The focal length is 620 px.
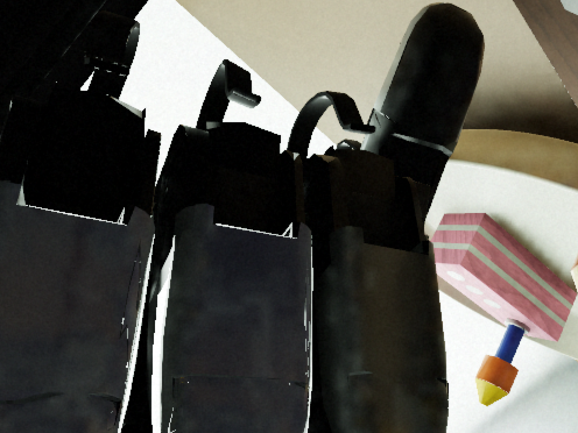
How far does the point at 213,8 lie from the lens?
0.855 ft

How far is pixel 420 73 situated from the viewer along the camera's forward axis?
0.125 m

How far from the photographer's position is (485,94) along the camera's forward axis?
206 millimetres

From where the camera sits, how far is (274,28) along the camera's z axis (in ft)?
0.811

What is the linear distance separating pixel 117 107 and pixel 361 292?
3.8cm

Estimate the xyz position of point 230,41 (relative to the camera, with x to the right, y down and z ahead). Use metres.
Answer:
(-0.023, -0.075, 0.279)

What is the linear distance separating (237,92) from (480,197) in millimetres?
194

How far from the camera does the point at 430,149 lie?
0.440 feet

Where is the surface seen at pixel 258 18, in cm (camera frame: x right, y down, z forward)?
(-1.0, -7.6, 24.7)

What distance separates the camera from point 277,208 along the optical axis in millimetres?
85

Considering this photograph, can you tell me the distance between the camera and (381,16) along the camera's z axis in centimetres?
20.1

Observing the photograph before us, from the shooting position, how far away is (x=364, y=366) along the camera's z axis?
0.072 m

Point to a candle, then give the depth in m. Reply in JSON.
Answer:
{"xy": [488, 377], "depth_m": 0.287}

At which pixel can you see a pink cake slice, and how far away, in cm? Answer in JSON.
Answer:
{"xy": [478, 253], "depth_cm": 27.1}
